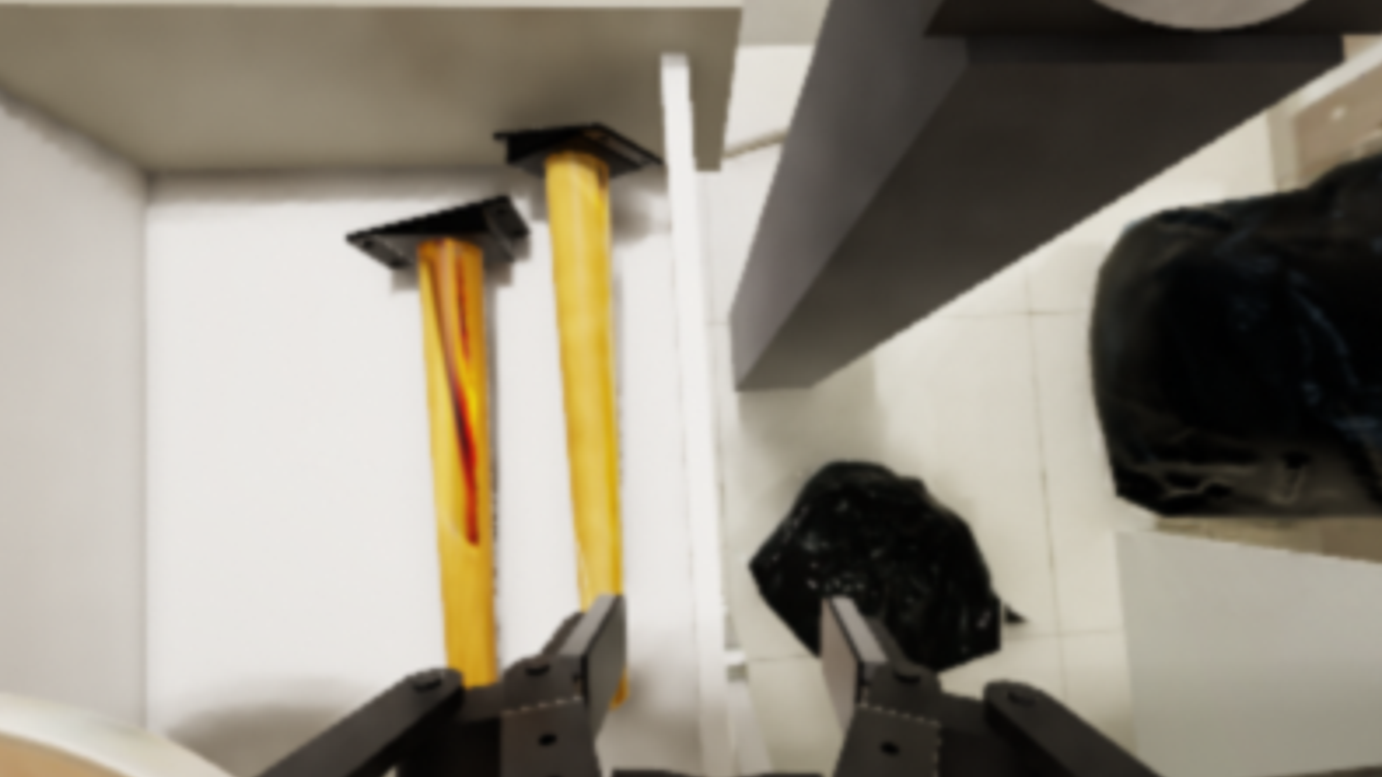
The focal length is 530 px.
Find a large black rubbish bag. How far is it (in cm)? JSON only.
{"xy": [1236, 351], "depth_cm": 72.3}
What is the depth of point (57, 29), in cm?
21.8
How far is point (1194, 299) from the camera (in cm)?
77.0
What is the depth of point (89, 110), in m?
0.26
